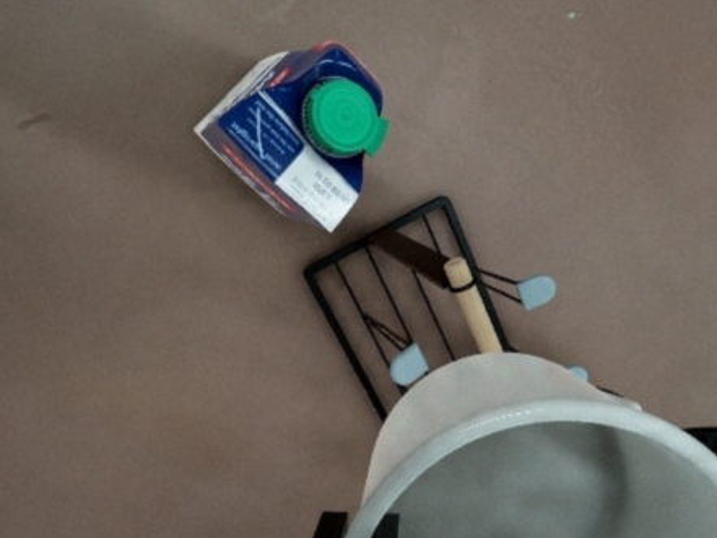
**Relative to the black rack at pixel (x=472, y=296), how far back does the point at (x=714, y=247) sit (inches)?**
10.3

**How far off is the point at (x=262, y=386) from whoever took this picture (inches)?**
19.9

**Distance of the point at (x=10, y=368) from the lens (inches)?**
18.0

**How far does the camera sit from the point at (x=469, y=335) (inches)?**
21.5

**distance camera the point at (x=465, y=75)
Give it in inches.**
19.5

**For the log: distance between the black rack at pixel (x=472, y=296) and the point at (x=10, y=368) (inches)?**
13.0

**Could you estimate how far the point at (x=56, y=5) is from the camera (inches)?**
16.6

